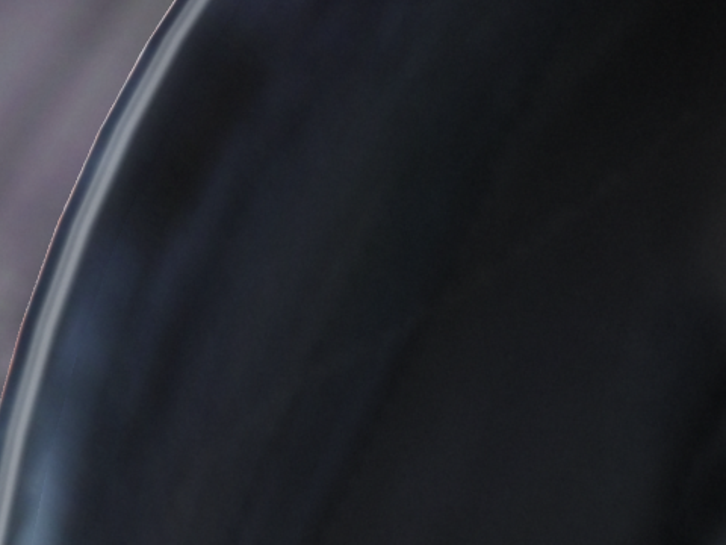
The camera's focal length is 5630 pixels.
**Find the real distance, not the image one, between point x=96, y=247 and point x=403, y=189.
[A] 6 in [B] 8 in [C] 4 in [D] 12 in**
[C]

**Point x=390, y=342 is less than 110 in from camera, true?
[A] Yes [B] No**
[A]

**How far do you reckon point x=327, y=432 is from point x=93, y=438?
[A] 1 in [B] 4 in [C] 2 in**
[B]

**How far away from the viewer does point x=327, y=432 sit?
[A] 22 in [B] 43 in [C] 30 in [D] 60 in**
[B]

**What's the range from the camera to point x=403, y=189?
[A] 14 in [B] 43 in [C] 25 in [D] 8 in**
[B]

